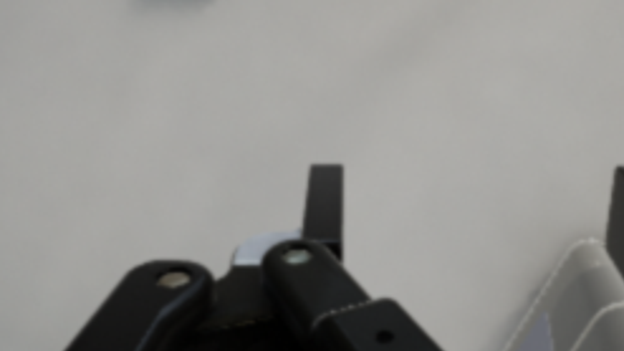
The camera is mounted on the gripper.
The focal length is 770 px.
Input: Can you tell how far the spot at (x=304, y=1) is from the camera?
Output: 30.9 cm.
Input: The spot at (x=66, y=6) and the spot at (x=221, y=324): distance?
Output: 23.5 cm.
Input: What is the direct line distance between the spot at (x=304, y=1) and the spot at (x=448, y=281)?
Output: 15.2 cm.
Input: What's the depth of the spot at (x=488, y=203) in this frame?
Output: 34.7 cm.
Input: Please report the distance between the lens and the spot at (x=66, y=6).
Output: 31.7 cm.
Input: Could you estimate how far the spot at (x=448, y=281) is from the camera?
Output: 36.8 cm.
